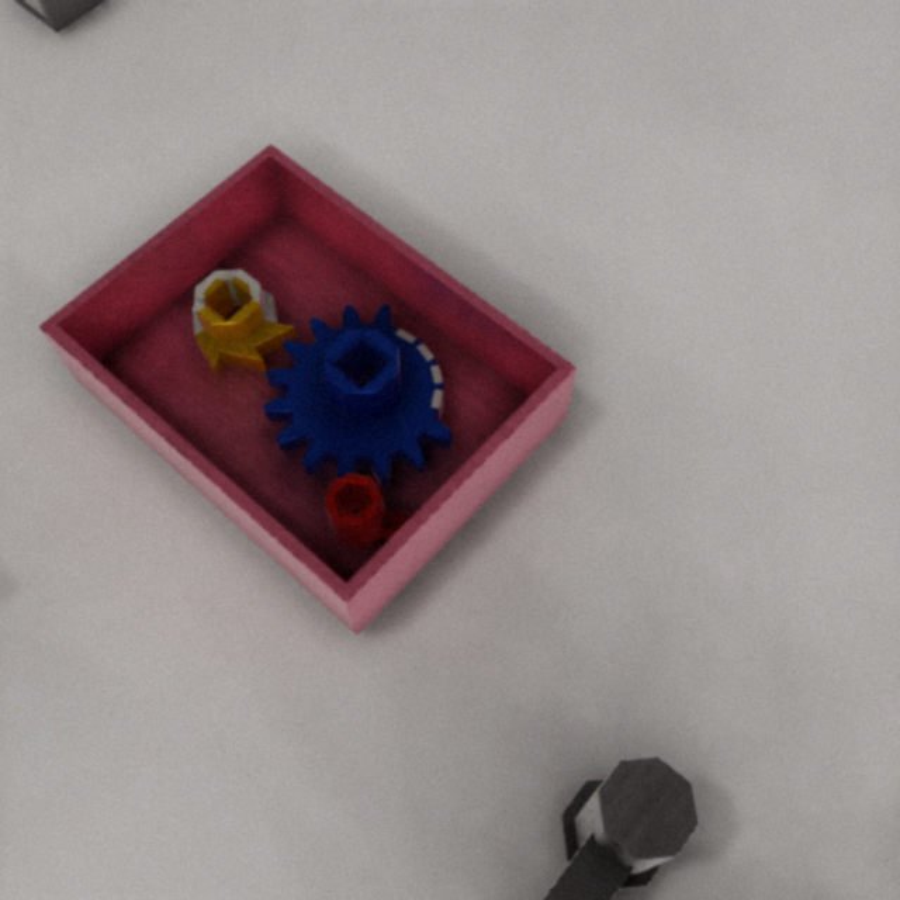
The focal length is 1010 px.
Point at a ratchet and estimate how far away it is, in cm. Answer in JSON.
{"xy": [227, 288], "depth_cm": 25.2}
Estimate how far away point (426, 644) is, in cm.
22.7
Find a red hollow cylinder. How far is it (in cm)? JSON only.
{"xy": [371, 518], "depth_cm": 22.0}
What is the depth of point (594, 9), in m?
0.316
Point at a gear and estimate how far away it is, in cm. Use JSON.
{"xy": [414, 380], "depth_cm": 24.3}
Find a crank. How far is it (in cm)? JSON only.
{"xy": [606, 834], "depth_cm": 16.9}
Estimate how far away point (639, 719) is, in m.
0.219
